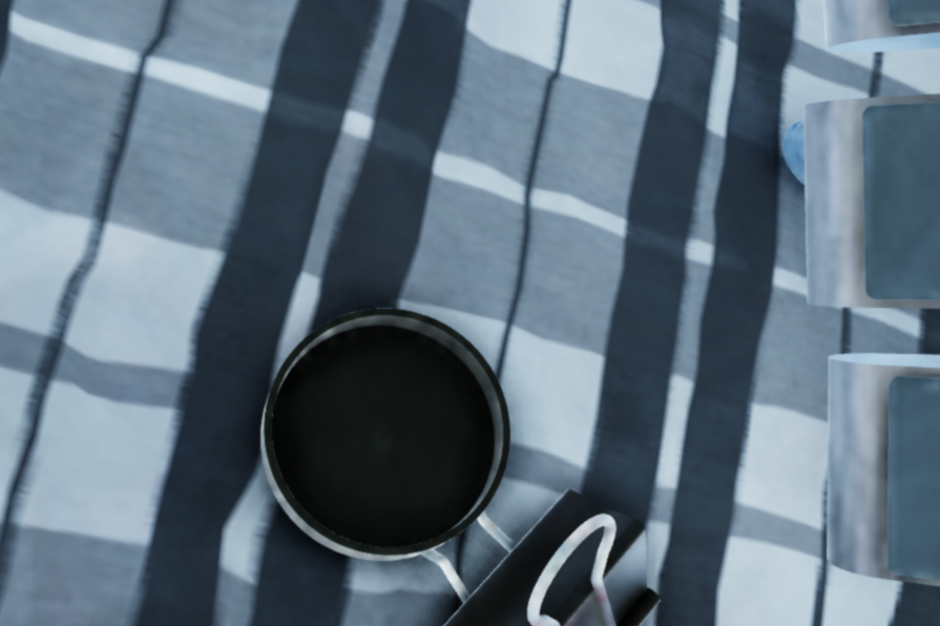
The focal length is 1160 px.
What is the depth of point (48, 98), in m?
0.15
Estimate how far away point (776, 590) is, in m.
0.18
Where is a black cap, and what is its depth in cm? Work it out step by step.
Location: (405, 409)
Edge pixels: (279, 503), (488, 364)
Apparent size = √((488 − 279)² + (503 − 364)²) = 251 px
True size ≈ 3.3 cm
Depth = focal length × true size / apparent size = 1160 × 3.3 / 251 = 15.3 cm
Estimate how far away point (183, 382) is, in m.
0.15
